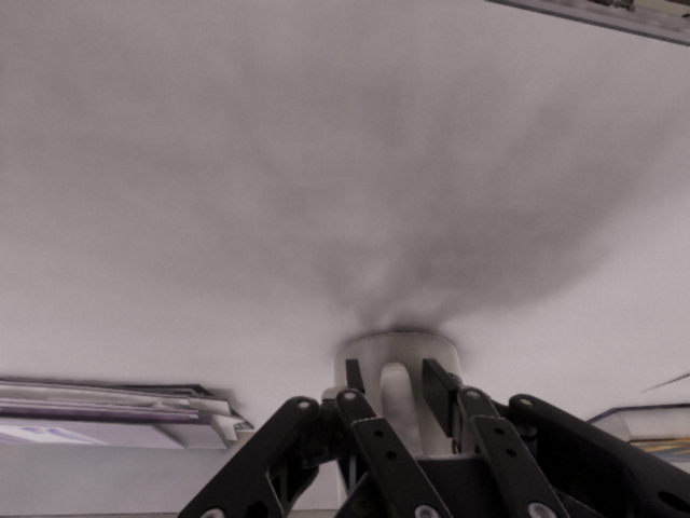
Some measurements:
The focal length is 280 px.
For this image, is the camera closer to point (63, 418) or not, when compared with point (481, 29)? No
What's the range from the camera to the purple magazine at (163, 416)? Approximately 11.1 inches
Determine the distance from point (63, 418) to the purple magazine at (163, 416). Approximately 3.7 inches
